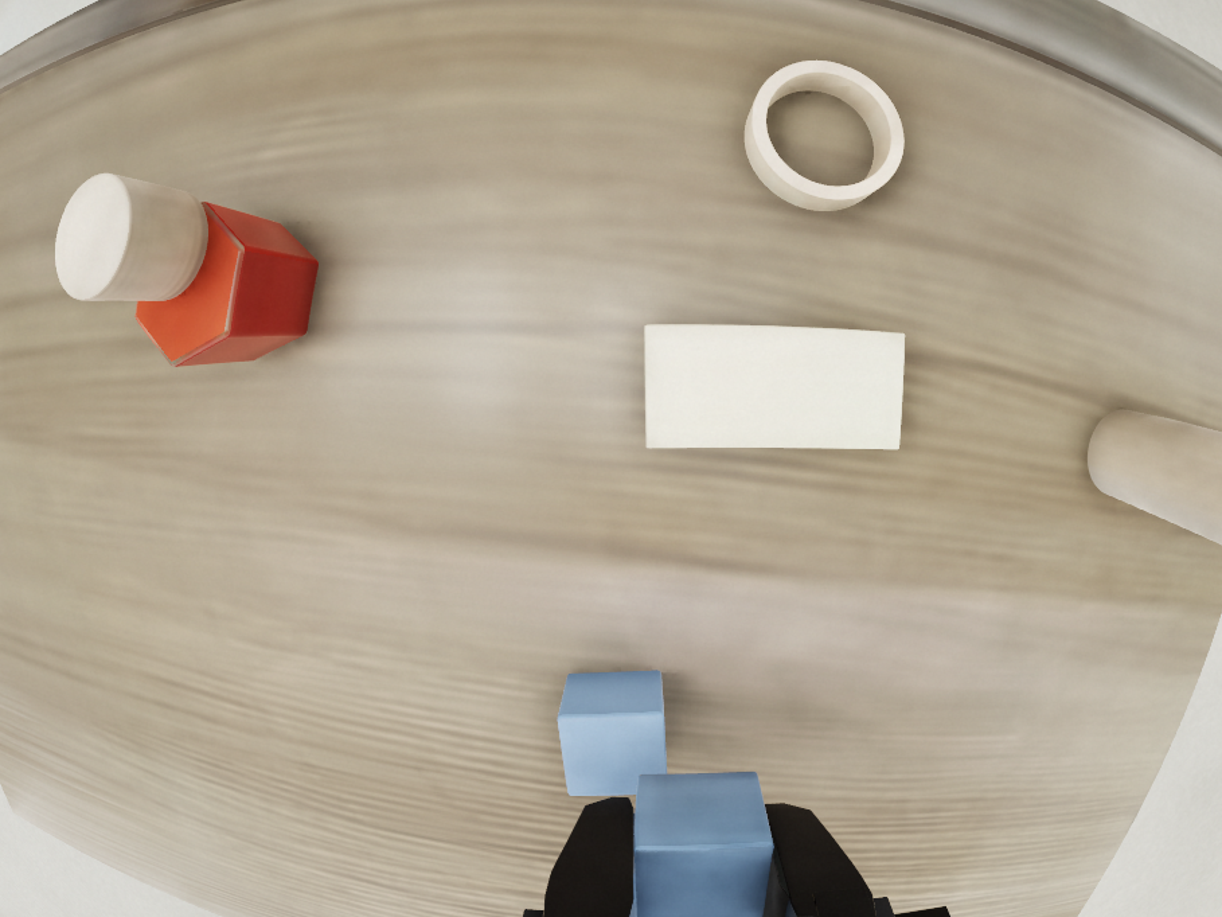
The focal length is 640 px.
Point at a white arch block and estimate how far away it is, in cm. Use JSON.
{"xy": [707, 383], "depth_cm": 14.1}
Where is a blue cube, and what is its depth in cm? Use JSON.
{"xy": [609, 748], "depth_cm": 17.0}
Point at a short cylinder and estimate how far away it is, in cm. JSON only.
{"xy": [100, 249], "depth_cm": 8.9}
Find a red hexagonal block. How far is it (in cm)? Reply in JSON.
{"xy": [256, 278], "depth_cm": 12.7}
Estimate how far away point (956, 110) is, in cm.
14.4
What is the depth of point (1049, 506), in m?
0.18
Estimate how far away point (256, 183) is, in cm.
14.8
